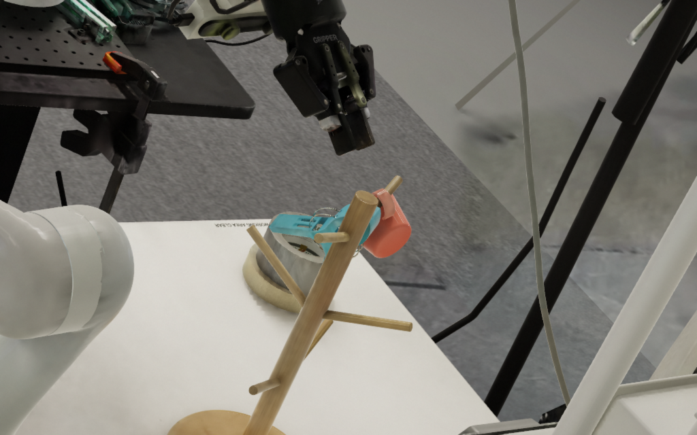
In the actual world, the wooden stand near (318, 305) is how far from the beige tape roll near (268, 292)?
I get 0.39m.
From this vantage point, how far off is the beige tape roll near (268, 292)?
I'd say 1.80m.
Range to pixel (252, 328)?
1.75m.
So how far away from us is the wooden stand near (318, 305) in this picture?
About 1.42m from the camera.
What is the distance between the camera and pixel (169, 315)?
Close to 1.71m.
